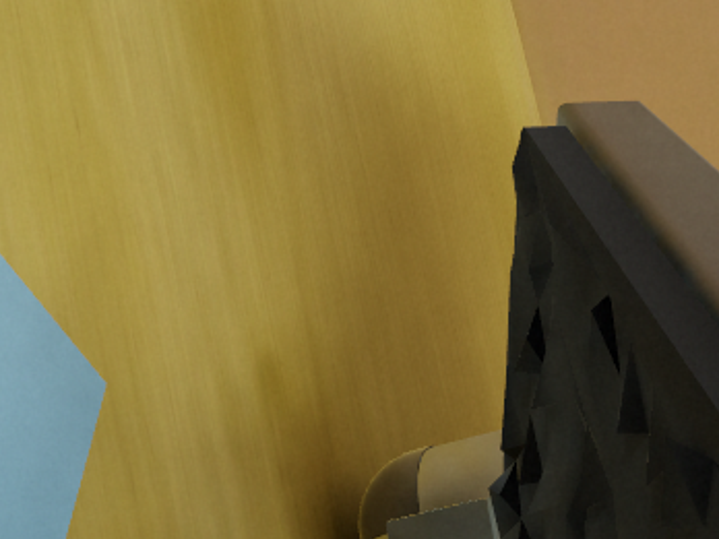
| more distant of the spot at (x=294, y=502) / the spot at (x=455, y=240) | spot at (x=455, y=240) |
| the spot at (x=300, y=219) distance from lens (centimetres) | 34 |
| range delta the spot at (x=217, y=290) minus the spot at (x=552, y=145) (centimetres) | 21 |
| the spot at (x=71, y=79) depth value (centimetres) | 28 |
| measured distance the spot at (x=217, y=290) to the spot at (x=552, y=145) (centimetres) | 22 |
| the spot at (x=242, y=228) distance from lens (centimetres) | 31 |
